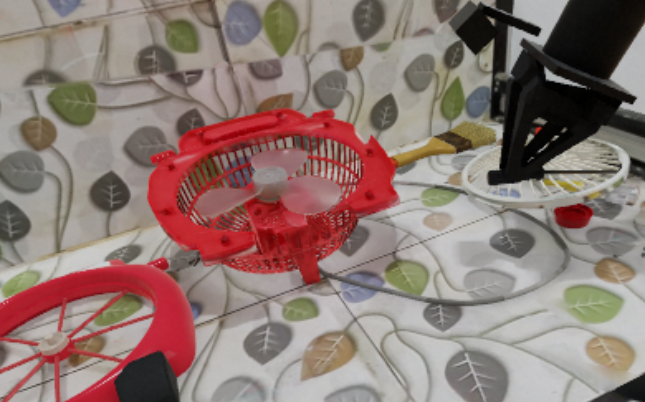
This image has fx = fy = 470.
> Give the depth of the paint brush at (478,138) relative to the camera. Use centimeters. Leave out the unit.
71.9
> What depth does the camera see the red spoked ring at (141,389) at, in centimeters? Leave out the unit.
36.4
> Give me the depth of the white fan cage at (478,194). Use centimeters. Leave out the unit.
56.1
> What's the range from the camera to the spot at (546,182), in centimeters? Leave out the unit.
58.1
